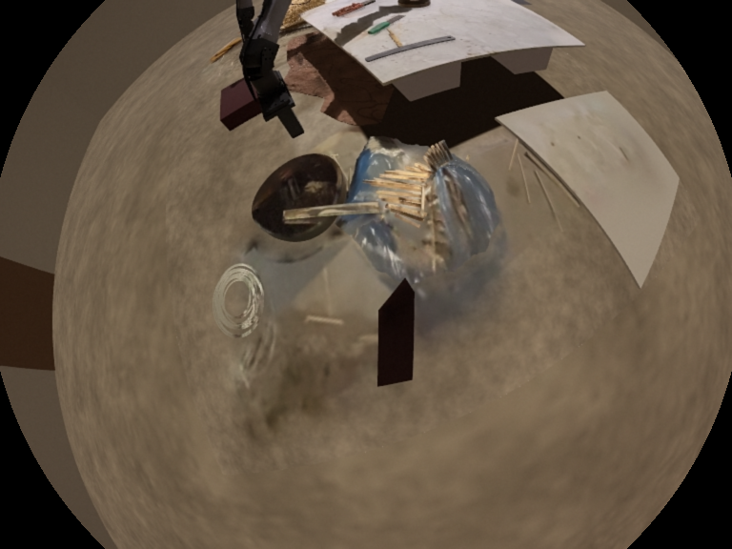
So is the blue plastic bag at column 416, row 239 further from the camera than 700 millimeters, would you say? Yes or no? no
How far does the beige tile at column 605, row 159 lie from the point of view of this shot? ~473 millimeters
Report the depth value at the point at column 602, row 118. ~496 millimeters
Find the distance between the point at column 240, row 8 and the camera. ~542 millimeters
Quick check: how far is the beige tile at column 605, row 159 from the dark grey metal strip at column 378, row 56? ~692 millimeters
